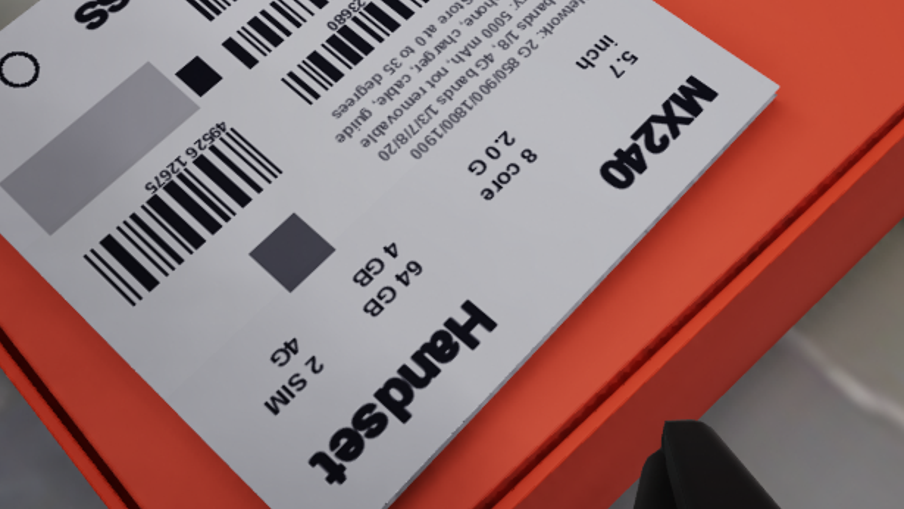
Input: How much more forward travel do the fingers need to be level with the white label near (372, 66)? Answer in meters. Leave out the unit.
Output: 0.077
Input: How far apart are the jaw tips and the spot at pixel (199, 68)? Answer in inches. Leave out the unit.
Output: 3.7
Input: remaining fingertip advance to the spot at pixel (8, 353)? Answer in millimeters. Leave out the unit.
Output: 50
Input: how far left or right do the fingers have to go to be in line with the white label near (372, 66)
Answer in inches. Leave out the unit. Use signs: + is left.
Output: 1.2
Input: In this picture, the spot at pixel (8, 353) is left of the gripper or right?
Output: left
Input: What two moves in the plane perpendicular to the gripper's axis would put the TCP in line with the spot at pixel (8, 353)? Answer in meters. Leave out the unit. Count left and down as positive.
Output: [0.071, 0.025]
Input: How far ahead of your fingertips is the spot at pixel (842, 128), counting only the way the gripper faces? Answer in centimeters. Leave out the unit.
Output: 7.1
